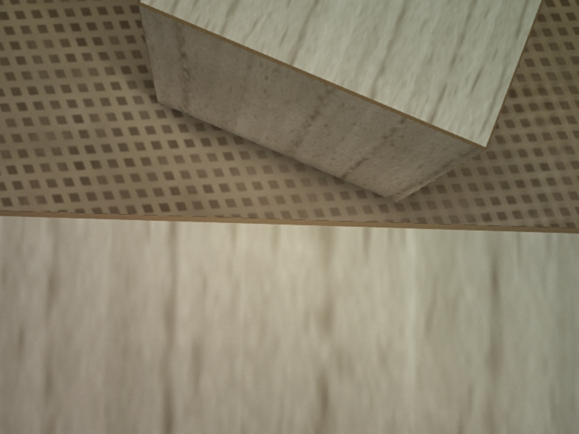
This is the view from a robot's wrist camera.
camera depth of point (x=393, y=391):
8.3 cm
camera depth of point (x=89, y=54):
26.6 cm
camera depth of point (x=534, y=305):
8.6 cm
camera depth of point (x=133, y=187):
26.2 cm
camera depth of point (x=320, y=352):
8.3 cm
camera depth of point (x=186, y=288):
8.3 cm
